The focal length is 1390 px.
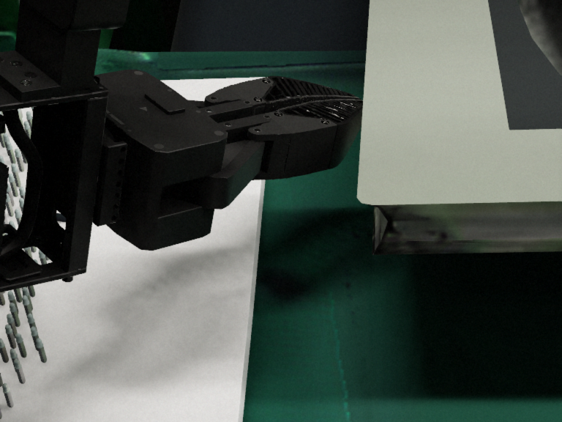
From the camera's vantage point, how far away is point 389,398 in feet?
2.369

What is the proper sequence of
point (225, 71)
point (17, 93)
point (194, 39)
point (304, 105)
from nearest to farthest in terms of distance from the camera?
point (17, 93) < point (304, 105) < point (225, 71) < point (194, 39)

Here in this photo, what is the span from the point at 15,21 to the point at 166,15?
4.606 ft

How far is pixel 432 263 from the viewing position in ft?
2.604

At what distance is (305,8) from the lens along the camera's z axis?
1.034 meters

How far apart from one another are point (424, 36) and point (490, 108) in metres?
0.116

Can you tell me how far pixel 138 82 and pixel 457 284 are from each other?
0.722 feet

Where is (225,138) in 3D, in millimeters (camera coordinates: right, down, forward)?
(-26, -34, 652)

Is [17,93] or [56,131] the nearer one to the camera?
[17,93]

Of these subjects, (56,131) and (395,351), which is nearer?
(56,131)

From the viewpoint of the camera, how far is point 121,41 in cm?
226.3

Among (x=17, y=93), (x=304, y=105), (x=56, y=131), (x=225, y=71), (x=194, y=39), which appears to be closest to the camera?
(x=17, y=93)

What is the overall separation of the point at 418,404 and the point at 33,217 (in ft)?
0.728

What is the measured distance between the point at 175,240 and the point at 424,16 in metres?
0.277

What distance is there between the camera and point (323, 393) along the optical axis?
2.388 ft

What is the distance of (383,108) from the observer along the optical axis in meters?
0.737

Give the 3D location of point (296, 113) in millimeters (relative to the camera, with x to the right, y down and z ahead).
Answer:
(8, -50, 720)

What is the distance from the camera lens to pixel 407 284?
0.783 metres

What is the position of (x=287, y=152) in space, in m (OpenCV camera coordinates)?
(0.003, -0.030, 0.704)

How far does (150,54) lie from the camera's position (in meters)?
0.971

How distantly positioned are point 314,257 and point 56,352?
160 mm

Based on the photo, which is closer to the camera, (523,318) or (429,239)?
(429,239)

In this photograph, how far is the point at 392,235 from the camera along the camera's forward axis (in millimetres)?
663
